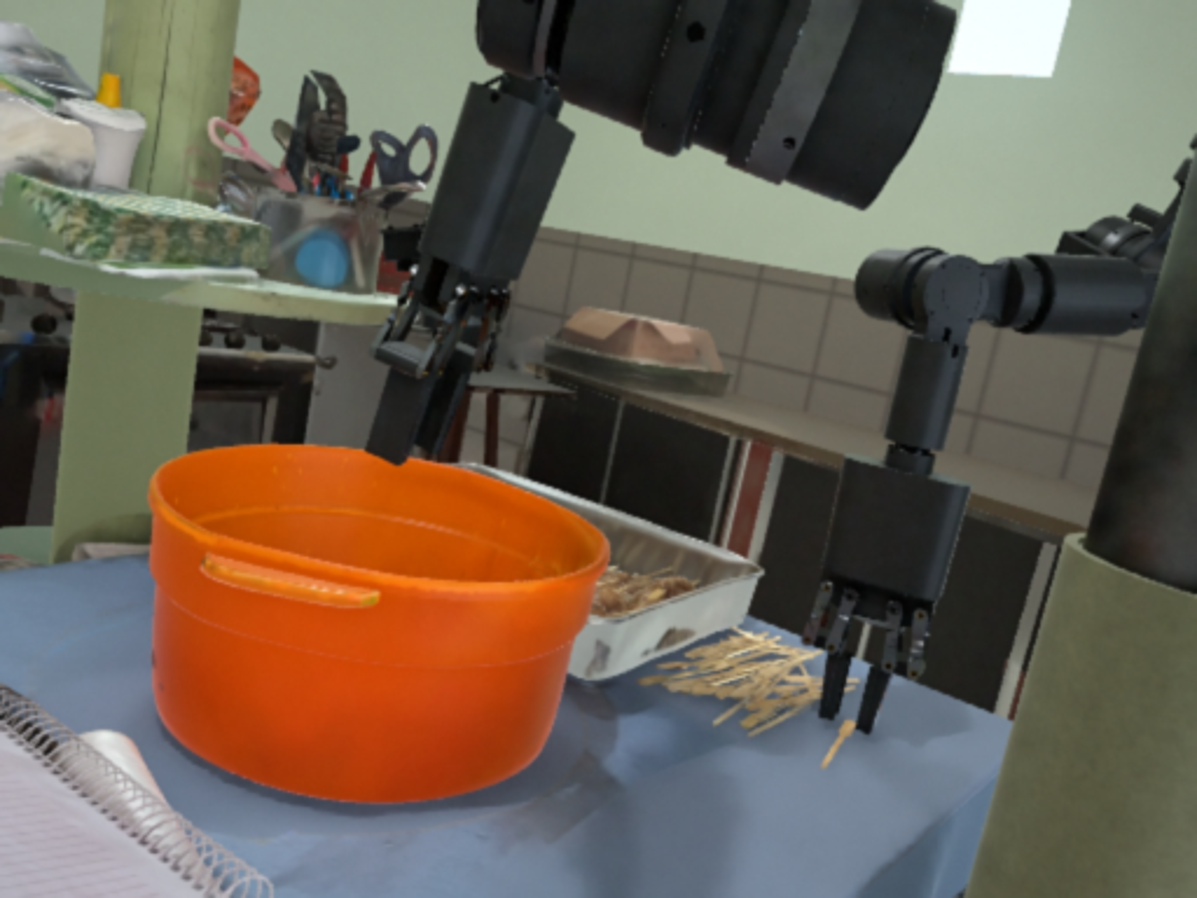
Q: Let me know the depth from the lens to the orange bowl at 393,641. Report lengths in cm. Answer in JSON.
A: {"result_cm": 55.7}
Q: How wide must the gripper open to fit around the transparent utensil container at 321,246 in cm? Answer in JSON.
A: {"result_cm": 6.2}
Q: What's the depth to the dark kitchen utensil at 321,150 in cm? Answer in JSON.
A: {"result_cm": 92.6}
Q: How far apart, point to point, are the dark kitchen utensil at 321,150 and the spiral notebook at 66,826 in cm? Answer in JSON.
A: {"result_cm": 65.1}
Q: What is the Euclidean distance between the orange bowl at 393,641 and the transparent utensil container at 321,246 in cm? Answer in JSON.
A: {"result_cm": 52.2}
